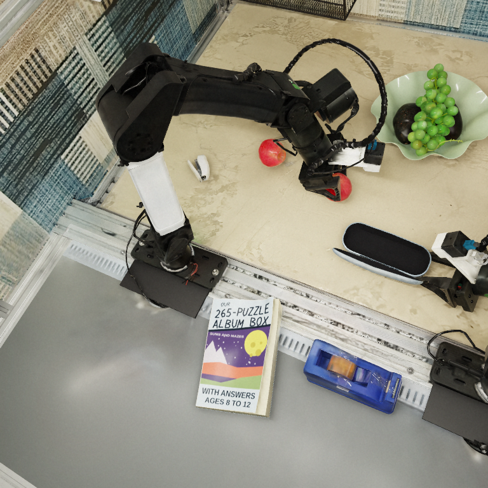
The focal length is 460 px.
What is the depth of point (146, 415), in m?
0.813
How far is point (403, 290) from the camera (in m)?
0.829
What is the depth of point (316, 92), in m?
0.736
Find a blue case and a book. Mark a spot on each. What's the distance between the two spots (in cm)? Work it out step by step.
Blue case: pixel (396, 258), depth ≈ 85.1 cm
Book: pixel (250, 323), depth ≈ 82.5 cm
Difference in the image plane ≈ 29.4 cm
Depth difference = 85.1 − 82.5 = 2.6 cm
Straight-line distance = √(difference in the image plane² + depth difference²) = √(29.4² + 2.6²) = 29.5 cm
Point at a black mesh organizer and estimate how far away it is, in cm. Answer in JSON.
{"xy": [318, 10], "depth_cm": 108.0}
